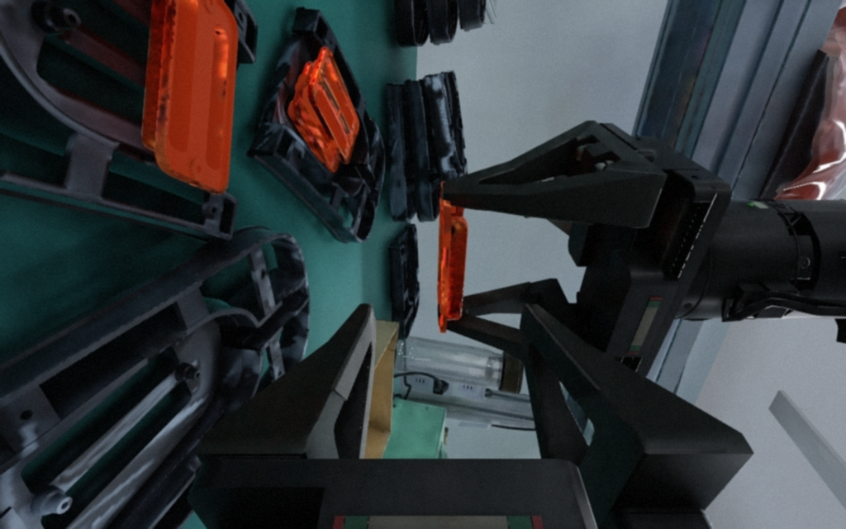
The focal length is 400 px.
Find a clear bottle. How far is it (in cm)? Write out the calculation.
Position in the image: (468, 371)
Opposite edges: (445, 381), (452, 343)
Apparent size = √((452 − 445)² + (381 − 343)²) = 39 px
Real size ≈ 5.9 cm
Distance from the camera = focal length × real size ÷ apparent size = 400 × 5.9 ÷ 39 = 60.5 cm
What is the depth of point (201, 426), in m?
0.182
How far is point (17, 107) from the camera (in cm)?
9.4
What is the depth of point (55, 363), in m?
0.110
